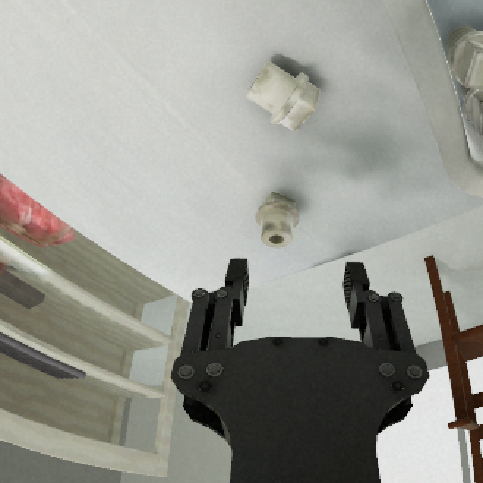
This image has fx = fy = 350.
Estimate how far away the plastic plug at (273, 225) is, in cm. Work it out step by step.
Physical size ~ 3.2 cm
Opposite edges: (267, 245), (284, 196)
Apparent size = sqrt((284 - 267)**2 + (245 - 196)**2) = 52 px
Depth = focal length * physical size / apparent size = 350 * 3.2 / 52 = 21.5 cm
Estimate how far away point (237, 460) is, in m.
0.082
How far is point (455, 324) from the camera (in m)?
1.497
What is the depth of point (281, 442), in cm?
8.8
